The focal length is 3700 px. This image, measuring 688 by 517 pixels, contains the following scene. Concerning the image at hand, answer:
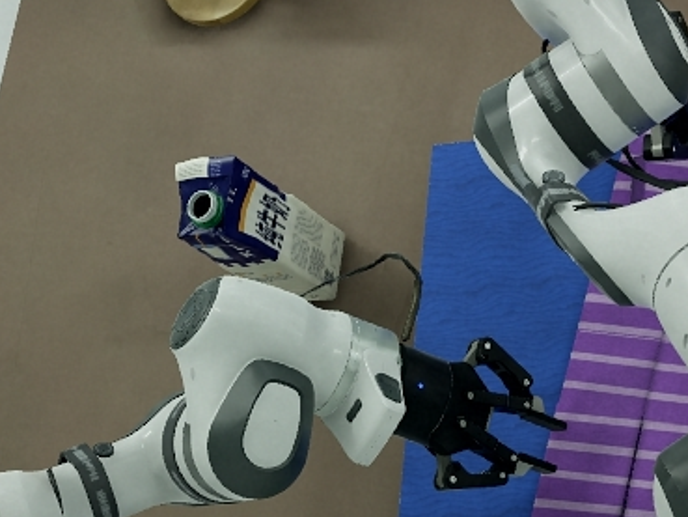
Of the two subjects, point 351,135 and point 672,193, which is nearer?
point 672,193

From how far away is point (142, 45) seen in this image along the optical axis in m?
3.74

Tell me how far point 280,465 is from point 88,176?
77.3 centimetres

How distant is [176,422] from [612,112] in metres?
0.46

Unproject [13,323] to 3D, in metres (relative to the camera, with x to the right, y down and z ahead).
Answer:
(-0.329, 0.065, 3.697)

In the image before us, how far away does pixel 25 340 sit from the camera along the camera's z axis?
12.082ft

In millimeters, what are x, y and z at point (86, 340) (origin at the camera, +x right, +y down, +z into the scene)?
(-253, 81, 3646)

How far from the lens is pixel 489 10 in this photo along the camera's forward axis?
355.1 centimetres

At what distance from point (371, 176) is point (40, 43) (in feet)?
1.47

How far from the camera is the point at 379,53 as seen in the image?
3596 mm

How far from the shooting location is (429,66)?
3.56 m

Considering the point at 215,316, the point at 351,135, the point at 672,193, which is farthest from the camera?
the point at 351,135

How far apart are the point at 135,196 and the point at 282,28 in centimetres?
22.2

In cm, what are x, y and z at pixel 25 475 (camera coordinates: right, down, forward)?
(-25.5, 17.3, 296.3)

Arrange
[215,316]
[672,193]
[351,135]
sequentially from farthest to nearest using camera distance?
[351,135], [215,316], [672,193]

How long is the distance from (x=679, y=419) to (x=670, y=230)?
461 millimetres

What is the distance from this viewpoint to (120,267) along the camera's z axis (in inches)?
143.98

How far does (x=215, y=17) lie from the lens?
3689 millimetres

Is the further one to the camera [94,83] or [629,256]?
[94,83]

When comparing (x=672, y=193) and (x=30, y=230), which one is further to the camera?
(x=30, y=230)

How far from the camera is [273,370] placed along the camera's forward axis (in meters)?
3.02

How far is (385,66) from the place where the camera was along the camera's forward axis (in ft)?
11.77

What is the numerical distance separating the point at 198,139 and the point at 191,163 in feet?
0.89
